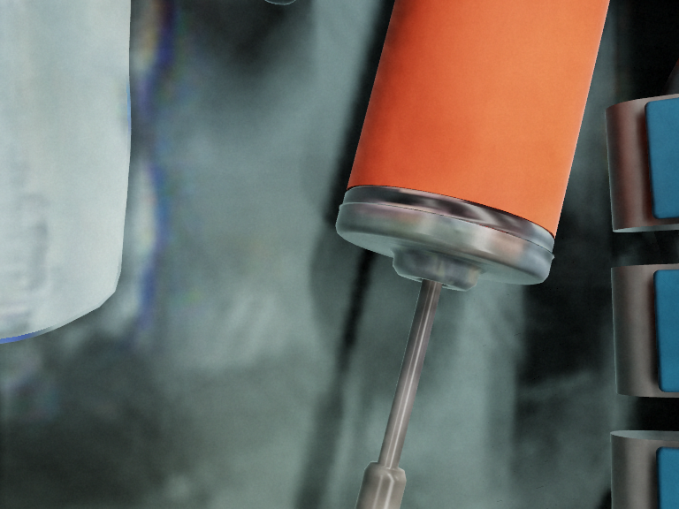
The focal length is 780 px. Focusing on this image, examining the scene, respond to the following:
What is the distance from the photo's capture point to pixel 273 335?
0.463 feet

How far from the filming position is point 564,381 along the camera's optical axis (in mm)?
189

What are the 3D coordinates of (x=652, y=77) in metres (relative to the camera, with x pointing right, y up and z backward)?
(0.081, 0.046, -0.200)

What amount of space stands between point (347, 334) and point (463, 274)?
30 mm

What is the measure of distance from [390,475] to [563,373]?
7.4cm

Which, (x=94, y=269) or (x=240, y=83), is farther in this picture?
(x=240, y=83)

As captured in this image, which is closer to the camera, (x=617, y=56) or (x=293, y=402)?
(x=293, y=402)

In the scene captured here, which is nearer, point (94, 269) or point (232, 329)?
point (94, 269)

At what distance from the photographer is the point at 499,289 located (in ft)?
0.570

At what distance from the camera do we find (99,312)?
0.402 ft

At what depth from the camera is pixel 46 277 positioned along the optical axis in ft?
0.311

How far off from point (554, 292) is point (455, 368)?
1.37 inches

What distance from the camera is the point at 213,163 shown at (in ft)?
0.432

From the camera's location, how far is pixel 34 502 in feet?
0.390

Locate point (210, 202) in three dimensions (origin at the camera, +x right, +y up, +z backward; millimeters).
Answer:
(-22, 9, -132)

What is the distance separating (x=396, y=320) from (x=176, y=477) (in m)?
0.053

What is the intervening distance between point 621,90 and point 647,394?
0.281 feet

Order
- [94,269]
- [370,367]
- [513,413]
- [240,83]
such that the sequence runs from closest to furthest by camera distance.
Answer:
[94,269], [240,83], [370,367], [513,413]

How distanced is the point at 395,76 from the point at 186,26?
0.035m

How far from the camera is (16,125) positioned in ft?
0.298

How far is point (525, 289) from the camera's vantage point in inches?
7.04

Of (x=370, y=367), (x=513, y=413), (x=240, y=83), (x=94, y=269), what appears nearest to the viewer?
(x=94, y=269)

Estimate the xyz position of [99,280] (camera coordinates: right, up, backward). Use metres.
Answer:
(-0.035, -0.004, -0.112)
